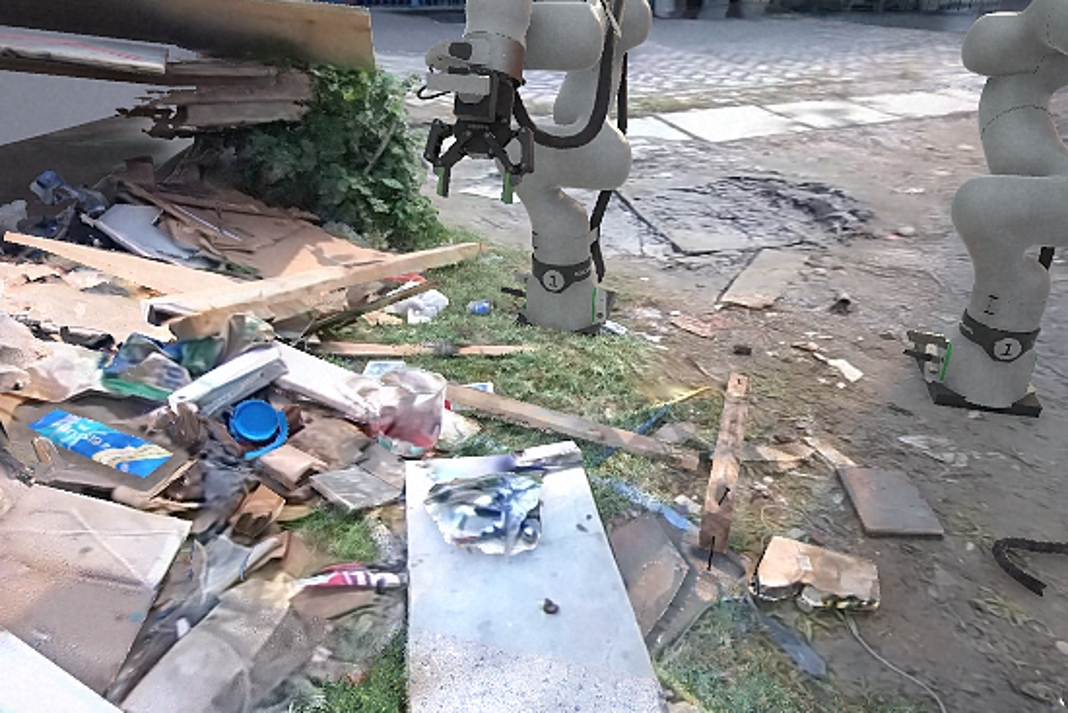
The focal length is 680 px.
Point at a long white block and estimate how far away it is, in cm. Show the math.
Location: (212, 379)
Edges: (172, 409), (277, 346)
Size in pixels = √((277 − 172)² + (409 − 346)²) = 122 px
Real size ≈ 16.7 cm
Depth = focal length × real size / size in pixels = 680 × 16.7 / 122 = 93.1 cm
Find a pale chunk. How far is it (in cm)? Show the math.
Location: (847, 576)
Edges: (759, 565), (879, 589)
Size in pixels = √((879 − 759)² + (589 − 565)²) = 122 px
Real size ≈ 14.2 cm
Depth = focal length × real size / size in pixels = 680 × 14.2 / 122 = 79.1 cm
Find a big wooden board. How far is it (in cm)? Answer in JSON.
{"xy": [119, 2], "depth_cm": 124.1}
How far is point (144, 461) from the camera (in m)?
0.80
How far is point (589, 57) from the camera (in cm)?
98.7
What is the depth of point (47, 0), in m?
1.24
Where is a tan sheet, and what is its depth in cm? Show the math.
Location: (92, 560)
Edges: (22, 640), (95, 498)
Size in pixels = √((95 − 22)² + (640 − 498)²) = 160 px
Real size ≈ 15.9 cm
Depth = focal length × real size / size in pixels = 680 × 15.9 / 160 = 67.6 cm
